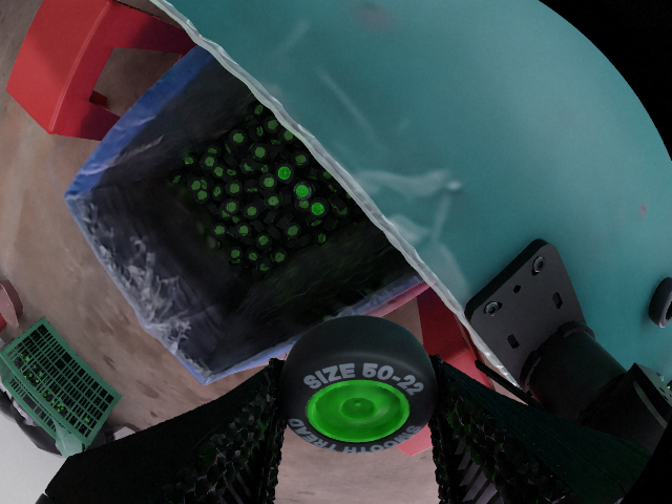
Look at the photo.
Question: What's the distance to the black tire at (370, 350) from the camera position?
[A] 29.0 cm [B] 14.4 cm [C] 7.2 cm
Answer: C

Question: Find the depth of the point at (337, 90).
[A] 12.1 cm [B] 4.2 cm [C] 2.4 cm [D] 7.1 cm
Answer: A

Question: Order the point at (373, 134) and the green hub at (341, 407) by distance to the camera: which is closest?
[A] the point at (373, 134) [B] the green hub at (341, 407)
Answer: B

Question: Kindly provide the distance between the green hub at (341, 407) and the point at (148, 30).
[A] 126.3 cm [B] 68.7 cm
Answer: B

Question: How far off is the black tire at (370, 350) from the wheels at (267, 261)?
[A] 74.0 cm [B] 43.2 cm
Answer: A

